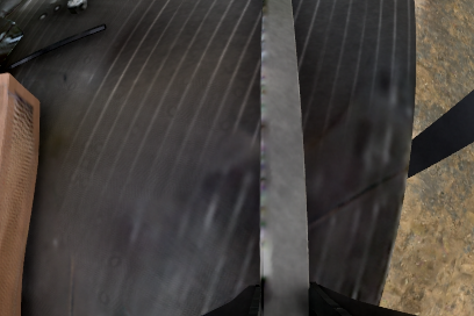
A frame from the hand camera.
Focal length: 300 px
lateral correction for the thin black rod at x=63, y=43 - 16.6 cm left
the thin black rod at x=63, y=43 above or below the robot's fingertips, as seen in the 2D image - Above
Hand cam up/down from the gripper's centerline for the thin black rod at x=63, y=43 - Up
